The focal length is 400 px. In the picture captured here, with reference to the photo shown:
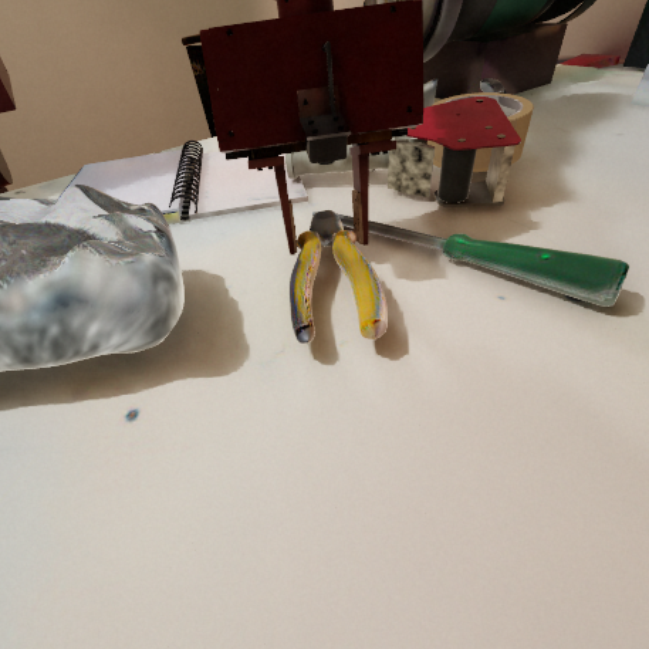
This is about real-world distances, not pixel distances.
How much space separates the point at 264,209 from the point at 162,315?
220 mm

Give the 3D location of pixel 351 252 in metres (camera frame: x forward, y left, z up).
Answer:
(0.292, -0.017, 0.055)

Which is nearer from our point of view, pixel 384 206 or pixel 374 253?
pixel 374 253

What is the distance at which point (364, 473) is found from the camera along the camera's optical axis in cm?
19.6

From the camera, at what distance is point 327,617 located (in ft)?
0.513

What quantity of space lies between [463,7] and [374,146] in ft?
1.474

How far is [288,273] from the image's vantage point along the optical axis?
12.48 inches

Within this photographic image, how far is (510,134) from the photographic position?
350mm

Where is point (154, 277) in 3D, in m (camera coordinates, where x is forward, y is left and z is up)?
(0.208, 0.095, 0.027)

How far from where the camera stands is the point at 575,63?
114.5 cm

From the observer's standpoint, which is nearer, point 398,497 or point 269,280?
point 398,497

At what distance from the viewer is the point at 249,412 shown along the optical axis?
221 millimetres

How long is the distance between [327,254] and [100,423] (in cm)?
21.0

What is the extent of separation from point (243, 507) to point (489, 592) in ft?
0.330

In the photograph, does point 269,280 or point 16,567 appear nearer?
point 16,567

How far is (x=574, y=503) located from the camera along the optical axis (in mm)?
187

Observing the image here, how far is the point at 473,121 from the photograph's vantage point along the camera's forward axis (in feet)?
1.242
